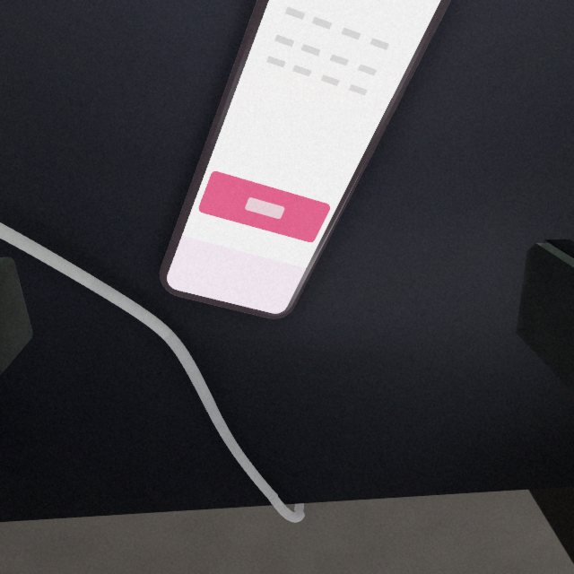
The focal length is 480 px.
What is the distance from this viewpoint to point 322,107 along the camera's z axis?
0.164 m

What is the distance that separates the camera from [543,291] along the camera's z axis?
72 mm

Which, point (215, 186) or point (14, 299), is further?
point (215, 186)

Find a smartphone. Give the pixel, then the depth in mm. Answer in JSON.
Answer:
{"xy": [272, 220], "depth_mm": 181}

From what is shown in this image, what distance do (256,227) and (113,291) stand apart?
62mm

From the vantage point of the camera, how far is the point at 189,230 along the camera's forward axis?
0.595 feet

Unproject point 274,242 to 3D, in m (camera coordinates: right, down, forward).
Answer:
(-0.005, -0.017, 0.185)

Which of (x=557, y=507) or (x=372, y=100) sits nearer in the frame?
(x=372, y=100)

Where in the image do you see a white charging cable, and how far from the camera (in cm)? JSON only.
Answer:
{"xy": [236, 451], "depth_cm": 22.7}

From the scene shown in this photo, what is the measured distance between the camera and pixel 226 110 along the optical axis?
0.535 ft

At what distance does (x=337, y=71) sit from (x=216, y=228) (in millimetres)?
70

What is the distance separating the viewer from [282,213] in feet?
0.590

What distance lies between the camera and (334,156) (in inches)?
6.76

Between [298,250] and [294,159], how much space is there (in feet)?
0.116

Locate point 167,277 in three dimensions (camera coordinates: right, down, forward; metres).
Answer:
(-0.047, -0.004, 0.190)

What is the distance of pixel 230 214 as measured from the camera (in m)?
0.179

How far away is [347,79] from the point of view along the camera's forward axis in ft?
0.526

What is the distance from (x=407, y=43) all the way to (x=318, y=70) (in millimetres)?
30

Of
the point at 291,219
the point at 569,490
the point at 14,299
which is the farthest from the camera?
the point at 569,490
